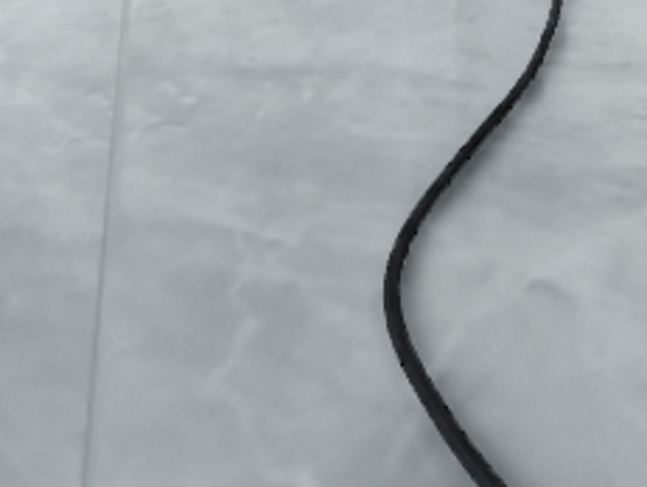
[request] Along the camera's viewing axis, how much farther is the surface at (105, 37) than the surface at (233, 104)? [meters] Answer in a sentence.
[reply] Behind the surface at (233, 104), at a greater camera distance, sits the surface at (105, 37), by 0.066m.
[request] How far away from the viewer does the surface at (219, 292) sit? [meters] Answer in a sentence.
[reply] The distance between the lens and the surface at (219, 292) is 0.235m.
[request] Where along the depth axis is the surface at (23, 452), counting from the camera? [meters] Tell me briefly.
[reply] The depth of the surface at (23, 452) is 0.196m.
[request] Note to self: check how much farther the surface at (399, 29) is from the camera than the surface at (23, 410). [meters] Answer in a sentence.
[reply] The depth of the surface at (399, 29) exceeds that of the surface at (23, 410) by 0.160m.
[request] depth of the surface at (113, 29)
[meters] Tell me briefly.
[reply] Measured from the camera, the surface at (113, 29) is 0.400m away.
